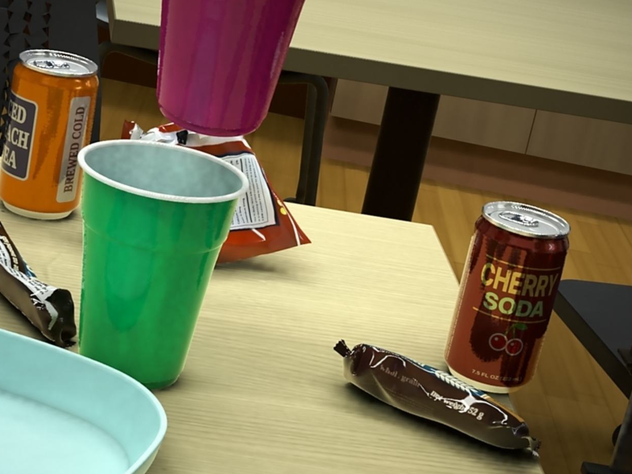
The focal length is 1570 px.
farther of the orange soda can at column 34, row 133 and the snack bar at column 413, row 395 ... orange soda can
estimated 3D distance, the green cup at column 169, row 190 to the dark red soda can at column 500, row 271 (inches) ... 7.8
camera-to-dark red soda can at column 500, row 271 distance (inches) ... 36.3
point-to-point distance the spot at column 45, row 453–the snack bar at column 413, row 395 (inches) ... 8.7
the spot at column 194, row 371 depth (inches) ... 35.3
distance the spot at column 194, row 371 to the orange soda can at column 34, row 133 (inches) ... 9.5
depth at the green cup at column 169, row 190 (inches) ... 35.1
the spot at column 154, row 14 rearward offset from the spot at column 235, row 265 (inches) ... 26.7
